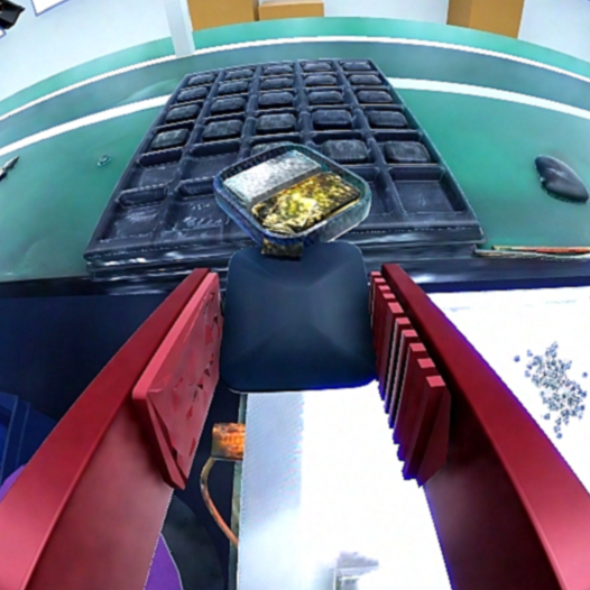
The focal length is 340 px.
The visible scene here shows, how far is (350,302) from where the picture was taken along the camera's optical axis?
0.260 ft

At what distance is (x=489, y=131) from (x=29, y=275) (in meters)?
0.568

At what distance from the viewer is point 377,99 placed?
1.164 ft

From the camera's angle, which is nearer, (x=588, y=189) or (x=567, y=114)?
(x=588, y=189)

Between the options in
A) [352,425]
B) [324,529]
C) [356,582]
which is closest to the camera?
[356,582]

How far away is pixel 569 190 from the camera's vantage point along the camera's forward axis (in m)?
0.274

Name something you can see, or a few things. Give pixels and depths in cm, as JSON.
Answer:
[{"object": "dark grey rounded block", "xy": [413, 151], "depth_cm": 28.1}, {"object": "orange electronic component", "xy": [223, 439], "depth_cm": 27.2}]

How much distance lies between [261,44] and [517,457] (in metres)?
0.865

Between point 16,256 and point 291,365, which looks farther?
point 16,256

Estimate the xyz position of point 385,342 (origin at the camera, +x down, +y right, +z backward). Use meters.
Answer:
(0.009, 0.017, -0.062)

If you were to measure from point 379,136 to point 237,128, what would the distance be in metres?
0.151

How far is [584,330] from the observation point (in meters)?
0.199

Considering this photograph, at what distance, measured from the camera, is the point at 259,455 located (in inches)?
7.85

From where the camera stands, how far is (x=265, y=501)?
177 millimetres

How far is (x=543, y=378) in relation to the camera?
17.5 centimetres

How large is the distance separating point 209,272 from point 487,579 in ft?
0.246

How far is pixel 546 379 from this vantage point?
17.5cm

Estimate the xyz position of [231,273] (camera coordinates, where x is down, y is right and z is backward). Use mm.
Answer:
(-6, -16, -86)
